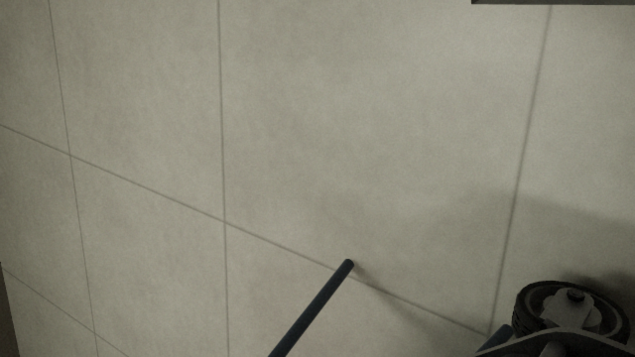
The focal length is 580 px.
Prompt: From the camera's point of view, how much farther is the point at (13, 86) than the point at (230, 281)?
Response: Around 0.4 metres deeper.

Prompt: Depth reading at the point at (287, 289)?
Response: 1.2 metres from the camera.

Prompt: Give the depth of the point at (103, 24) relative to the camera.
Response: Around 1.3 metres.

Prompt: I'd like to know which is nearer the camera: the point at (45, 110) or the point at (355, 231).
Response: The point at (355, 231) is closer.

Prompt: Compute the depth of the point at (107, 200) in camera coordinates.
Response: 1.5 metres.

Prompt: Report the point-to-point distance between the point at (107, 200) and the point at (230, 281).
Response: Around 0.5 metres, point to point.

Prompt: Distance, the point at (355, 231) to the point at (103, 24)?
Response: Somewhere around 0.8 metres.

